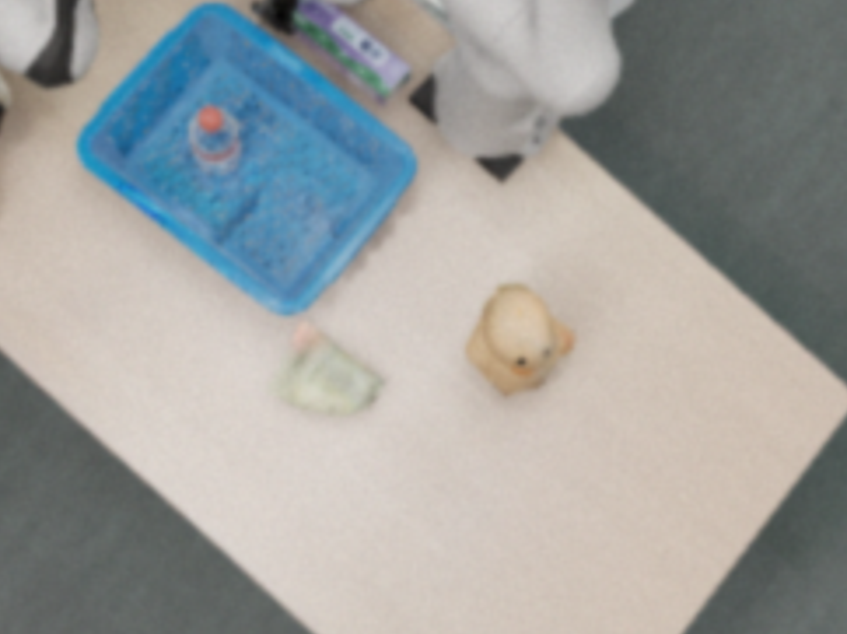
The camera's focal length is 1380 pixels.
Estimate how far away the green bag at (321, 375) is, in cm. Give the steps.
Physical size: about 12.9 cm
Opposite edges: (283, 356), (373, 401)
Apparent size = sqrt((373 - 283)^2 + (401 - 356)^2) = 101 px
Distance from the camera = focal length * physical size / apparent size = 1380 * 12.9 / 101 = 176.3 cm
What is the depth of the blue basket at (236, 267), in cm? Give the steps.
Physical size: about 36.0 cm
Opposite edges: (133, 66), (361, 245)
Apparent size = sqrt((361 - 133)^2 + (245 - 66)^2) = 290 px
Distance from the camera = focal length * physical size / apparent size = 1380 * 36.0 / 290 = 171.3 cm
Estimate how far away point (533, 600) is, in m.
1.75
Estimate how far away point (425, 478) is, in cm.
175.9
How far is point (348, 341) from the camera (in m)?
1.78
